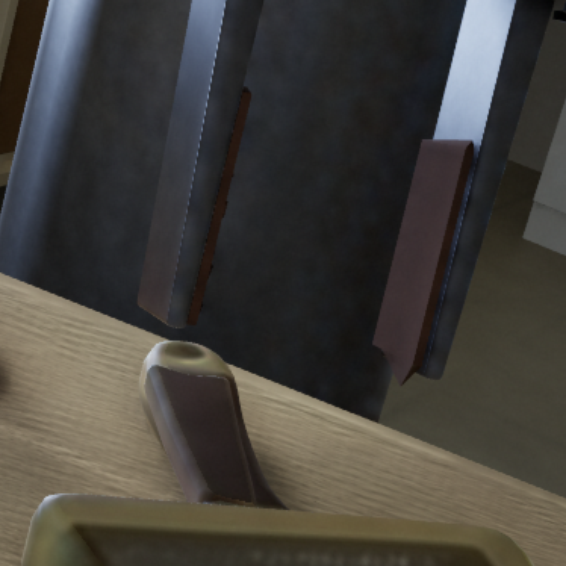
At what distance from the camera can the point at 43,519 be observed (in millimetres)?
364

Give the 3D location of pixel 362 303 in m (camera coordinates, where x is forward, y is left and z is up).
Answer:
(0.648, -0.027, -0.007)

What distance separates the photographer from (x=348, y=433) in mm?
478

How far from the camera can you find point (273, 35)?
59.5cm

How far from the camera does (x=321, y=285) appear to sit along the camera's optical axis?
2.078 ft

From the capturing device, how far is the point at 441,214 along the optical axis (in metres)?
0.391

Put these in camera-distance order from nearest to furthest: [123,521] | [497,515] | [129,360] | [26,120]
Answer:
[123,521] < [497,515] < [129,360] < [26,120]

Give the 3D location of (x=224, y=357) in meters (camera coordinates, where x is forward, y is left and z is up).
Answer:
(0.634, 0.020, -0.025)

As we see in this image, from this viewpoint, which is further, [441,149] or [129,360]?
[129,360]

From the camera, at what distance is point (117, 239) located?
62.7 cm

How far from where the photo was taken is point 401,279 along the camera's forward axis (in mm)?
403

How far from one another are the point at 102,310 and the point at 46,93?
7.8 centimetres

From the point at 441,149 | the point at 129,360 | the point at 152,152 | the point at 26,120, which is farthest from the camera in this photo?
the point at 26,120

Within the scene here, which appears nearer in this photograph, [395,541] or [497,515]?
[395,541]

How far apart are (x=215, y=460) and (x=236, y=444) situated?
0.011 m

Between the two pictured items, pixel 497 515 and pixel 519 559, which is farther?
pixel 497 515

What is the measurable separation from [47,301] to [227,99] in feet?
0.517

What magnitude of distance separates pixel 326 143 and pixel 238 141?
243 mm

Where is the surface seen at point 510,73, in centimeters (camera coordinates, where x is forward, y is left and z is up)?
(38.4, -4.7, 4.3)

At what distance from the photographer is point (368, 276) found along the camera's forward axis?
0.644m

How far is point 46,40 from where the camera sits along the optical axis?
2.141 ft

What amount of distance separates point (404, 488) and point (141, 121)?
20.2cm

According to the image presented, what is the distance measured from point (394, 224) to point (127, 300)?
0.308ft
